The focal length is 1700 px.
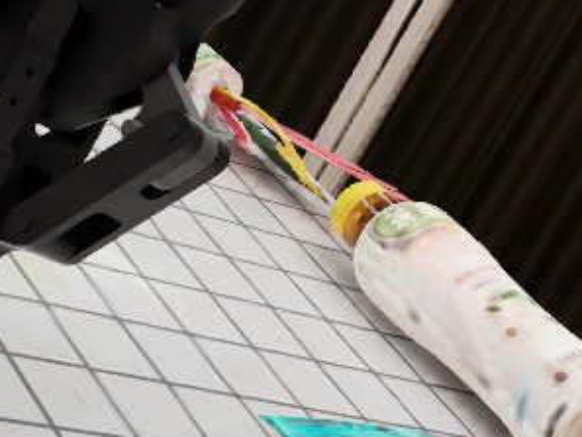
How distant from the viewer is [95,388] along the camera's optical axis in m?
0.68

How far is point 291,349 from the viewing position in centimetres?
81.5

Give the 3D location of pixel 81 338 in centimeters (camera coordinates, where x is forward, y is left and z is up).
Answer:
(71.0, 8.6, -4.9)

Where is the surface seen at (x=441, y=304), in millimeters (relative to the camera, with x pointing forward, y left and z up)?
(870, -77, -44)

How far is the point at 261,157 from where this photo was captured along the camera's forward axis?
1083 millimetres

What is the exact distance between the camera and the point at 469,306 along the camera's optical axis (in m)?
0.86

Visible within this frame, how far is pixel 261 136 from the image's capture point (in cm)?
106.6

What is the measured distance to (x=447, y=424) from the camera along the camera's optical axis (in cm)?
83.1

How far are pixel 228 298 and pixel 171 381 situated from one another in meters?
0.12

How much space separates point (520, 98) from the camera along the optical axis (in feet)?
4.83

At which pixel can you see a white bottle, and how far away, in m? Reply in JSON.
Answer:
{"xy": [567, 381], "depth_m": 0.810}

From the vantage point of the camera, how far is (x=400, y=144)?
1.58 meters

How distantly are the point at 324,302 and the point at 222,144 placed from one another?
0.44 metres
